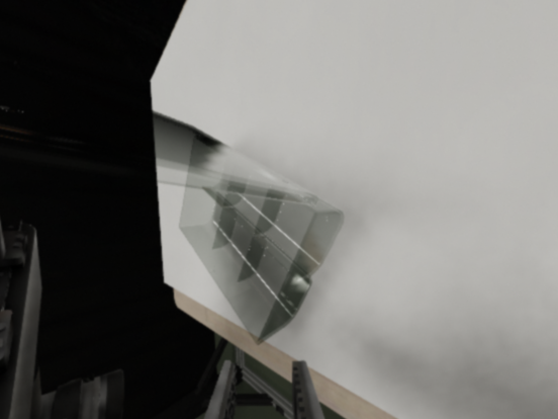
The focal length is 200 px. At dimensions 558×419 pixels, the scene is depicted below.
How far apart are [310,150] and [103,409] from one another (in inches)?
13.89

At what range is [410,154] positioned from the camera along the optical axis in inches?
4.91

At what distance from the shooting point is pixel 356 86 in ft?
0.48

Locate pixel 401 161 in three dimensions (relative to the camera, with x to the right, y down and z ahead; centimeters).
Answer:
(7.4, -2.9, 12.8)

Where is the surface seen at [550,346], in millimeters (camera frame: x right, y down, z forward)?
(116, 59, 92)

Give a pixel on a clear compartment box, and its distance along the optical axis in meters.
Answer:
(263, 217), 0.181 meters

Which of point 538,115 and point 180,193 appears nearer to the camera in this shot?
point 538,115

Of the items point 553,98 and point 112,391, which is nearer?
point 553,98

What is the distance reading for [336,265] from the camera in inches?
6.26

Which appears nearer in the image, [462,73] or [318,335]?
[462,73]

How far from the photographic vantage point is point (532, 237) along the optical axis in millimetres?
95

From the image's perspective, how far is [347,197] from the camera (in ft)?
0.50

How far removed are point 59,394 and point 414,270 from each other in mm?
364

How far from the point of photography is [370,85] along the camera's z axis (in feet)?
0.46

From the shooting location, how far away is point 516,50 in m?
0.10

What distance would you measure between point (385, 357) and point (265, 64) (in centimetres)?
26.9

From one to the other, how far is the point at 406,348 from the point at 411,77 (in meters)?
0.16

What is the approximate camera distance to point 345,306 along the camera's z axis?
155mm
